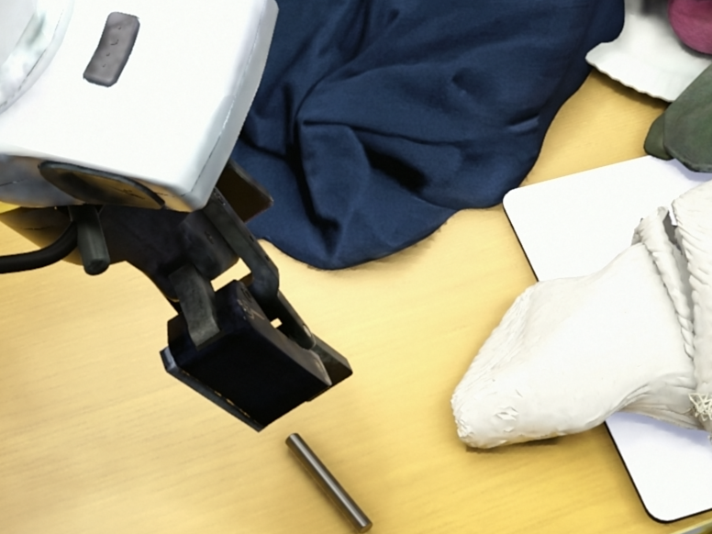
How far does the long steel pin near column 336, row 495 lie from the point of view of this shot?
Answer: Maybe 69.0 cm.
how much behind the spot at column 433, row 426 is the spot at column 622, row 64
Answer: About 11.6 cm.
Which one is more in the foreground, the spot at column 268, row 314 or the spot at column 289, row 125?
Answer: The spot at column 268, row 314, I think.
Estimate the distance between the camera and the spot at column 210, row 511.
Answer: It's about 69.4 cm away.
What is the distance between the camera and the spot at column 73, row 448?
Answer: Its depth is about 71.3 cm.
